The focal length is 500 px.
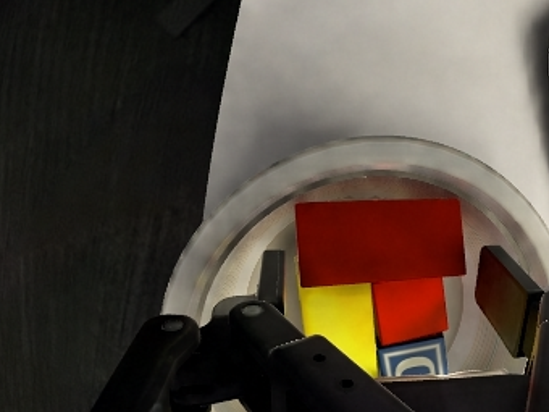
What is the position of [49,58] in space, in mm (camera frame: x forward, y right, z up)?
(960, -480, 323)

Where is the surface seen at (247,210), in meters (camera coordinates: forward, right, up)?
(0.157, -0.008, -0.002)

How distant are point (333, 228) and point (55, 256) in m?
1.005

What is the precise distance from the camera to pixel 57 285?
1.035 metres

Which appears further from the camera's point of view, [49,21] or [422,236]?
[49,21]

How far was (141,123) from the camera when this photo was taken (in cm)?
98.0

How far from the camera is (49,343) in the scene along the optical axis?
1057 millimetres

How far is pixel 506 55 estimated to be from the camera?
8.13 inches

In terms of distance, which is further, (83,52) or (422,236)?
(83,52)

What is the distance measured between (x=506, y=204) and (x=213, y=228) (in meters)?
0.098

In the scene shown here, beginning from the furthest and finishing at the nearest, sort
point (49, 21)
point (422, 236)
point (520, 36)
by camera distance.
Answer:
point (49, 21), point (520, 36), point (422, 236)

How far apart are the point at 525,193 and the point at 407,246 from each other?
96 mm

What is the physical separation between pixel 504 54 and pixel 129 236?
0.918 metres

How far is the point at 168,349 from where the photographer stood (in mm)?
99

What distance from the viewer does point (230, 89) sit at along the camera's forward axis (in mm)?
211

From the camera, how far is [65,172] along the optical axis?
997 mm

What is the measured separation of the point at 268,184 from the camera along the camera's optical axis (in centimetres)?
15.5
